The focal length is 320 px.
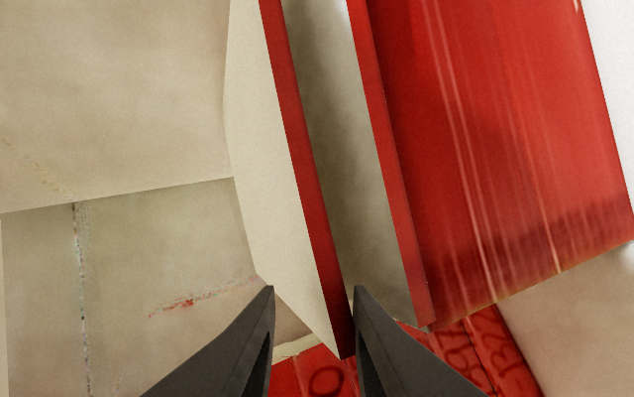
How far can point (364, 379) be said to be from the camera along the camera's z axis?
0.093 metres

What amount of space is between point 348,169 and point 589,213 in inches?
5.05

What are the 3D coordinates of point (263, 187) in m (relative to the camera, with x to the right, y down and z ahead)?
(-0.028, -0.006, 0.167)

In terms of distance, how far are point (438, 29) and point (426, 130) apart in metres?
0.045

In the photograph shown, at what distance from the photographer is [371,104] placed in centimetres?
10.5

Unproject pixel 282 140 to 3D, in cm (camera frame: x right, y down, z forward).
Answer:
(-1.2, -2.0, 11.0)

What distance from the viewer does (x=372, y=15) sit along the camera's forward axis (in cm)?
11.9

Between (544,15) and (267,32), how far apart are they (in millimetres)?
146

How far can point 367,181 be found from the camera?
114mm

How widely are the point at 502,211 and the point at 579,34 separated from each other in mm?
117

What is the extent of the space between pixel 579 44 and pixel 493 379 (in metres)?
0.224

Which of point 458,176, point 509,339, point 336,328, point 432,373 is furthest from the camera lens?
point 509,339

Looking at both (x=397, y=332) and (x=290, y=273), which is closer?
(x=397, y=332)

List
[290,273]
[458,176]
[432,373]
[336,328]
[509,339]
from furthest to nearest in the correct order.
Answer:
1. [509,339]
2. [290,273]
3. [458,176]
4. [336,328]
5. [432,373]

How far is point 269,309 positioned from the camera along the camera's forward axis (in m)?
0.100

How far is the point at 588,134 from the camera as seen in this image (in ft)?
0.538

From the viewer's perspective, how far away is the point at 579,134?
161mm

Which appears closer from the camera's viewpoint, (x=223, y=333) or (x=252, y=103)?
(x=223, y=333)

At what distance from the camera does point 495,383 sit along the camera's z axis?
233mm

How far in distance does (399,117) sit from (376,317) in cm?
7.2

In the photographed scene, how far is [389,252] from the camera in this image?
0.111m

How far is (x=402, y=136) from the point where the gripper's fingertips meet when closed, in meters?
0.067

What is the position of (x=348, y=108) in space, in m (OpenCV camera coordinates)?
(0.011, -0.032, 0.115)

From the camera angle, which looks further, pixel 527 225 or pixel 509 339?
pixel 509 339

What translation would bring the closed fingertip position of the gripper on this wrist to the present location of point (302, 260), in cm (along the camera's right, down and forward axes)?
(-0.4, -1.2, 0.7)

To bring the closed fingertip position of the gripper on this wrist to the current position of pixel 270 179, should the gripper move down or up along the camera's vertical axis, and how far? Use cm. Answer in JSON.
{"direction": "up", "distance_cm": 4.4}

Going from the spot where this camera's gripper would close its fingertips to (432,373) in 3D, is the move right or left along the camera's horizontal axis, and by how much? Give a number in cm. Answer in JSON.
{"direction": "right", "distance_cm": 2.3}
